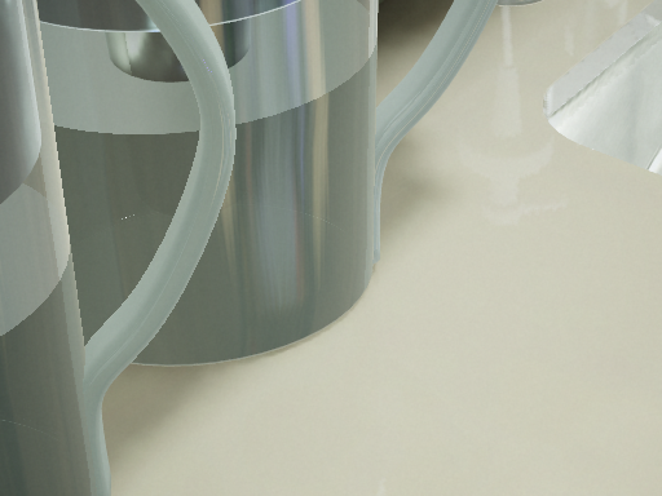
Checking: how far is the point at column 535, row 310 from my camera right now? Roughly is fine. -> Approx. 70 cm.
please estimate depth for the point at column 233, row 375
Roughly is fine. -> Approx. 68 cm.
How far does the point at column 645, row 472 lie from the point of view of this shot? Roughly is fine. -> Approx. 63 cm.
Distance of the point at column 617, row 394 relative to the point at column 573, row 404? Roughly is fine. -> Approx. 2 cm.
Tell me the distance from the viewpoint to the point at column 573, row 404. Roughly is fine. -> Approx. 66 cm.
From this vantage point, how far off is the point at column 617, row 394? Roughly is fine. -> Approx. 66 cm.
